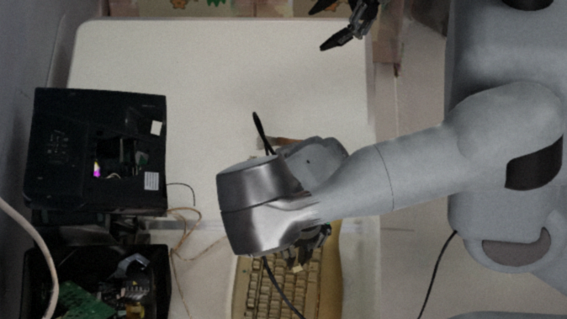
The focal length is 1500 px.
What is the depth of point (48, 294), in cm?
245.1
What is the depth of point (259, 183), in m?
1.81
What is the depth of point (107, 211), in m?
2.42
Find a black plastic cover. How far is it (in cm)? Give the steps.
Position in the image: (66, 167)
Opposite edges: (28, 147), (165, 155)
Apparent span = sqrt((165 - 28)**2 + (155 - 147)**2) = 137 px
Physical span ~ 22.8 cm
Distance from the camera = focal length * physical span / apparent span = 1500 * 22.8 / 137 = 249.6 cm
